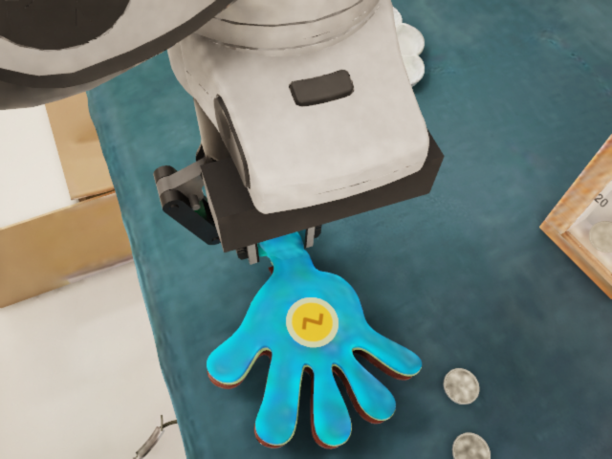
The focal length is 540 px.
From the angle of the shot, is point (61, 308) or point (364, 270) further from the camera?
point (61, 308)

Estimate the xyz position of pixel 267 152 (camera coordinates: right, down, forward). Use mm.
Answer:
(-12, -25, 172)

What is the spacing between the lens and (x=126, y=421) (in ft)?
3.26

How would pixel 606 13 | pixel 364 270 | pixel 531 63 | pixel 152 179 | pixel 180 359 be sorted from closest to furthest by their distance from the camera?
pixel 180 359 → pixel 364 270 → pixel 152 179 → pixel 531 63 → pixel 606 13

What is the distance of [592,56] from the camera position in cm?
55.2

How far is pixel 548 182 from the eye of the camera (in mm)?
468

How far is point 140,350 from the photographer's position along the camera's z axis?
106.2 centimetres

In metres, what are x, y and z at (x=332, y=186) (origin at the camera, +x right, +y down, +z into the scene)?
(0.009, -0.014, 0.178)

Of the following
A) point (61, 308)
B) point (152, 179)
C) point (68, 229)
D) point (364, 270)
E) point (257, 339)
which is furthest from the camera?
point (61, 308)

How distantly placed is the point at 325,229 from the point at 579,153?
0.809 ft

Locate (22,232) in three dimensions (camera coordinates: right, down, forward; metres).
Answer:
(-0.499, 0.006, 0.942)

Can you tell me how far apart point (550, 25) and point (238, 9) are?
0.52m

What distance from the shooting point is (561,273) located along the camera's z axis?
0.42m

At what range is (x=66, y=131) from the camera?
3.356 feet

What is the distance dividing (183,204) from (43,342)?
3.067ft

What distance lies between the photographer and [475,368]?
0.38 metres

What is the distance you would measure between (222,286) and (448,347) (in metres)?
0.17

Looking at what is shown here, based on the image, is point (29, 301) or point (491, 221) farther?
point (29, 301)

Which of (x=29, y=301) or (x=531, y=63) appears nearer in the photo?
(x=531, y=63)

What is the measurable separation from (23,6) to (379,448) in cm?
32.9

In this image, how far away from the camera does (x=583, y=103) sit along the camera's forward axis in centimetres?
51.8

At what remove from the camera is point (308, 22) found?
0.570ft

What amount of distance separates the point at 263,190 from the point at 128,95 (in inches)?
15.20
